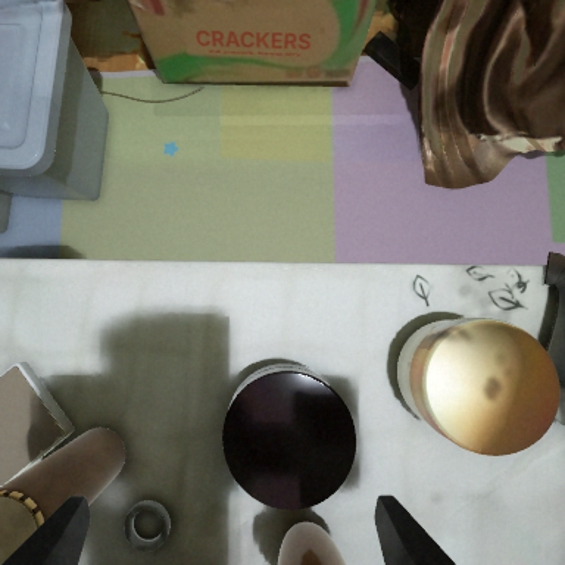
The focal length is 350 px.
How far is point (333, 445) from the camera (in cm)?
18.7
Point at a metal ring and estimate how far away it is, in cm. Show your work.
Pixel: (152, 546)
Edges: (129, 544), (164, 509)
Size in the image = sqrt((164 - 129)**2 + (544 - 509)**2) = 49 px
True size ~ 2.9 cm
Depth = focal length * true size / size in the image = 350 * 2.9 / 49 = 20.7 cm
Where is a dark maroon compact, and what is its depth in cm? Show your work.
Pixel: (287, 467)
Edges: (289, 367), (289, 510)
Size in the image = 510 - 367 = 143 px
True size ~ 7.5 cm
Depth = focal length * true size / size in the image = 350 * 7.5 / 143 = 18.4 cm
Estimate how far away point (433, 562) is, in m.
0.077
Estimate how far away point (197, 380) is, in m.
0.227
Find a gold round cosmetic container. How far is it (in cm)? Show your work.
Pixel: (493, 371)
Edges: (478, 317), (478, 454)
Size in the image = 454 - 317 = 137 px
True size ~ 7.0 cm
Depth = focal length * true size / size in the image = 350 * 7.0 / 137 = 17.9 cm
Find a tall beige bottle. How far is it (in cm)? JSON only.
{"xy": [49, 475], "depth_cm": 15.9}
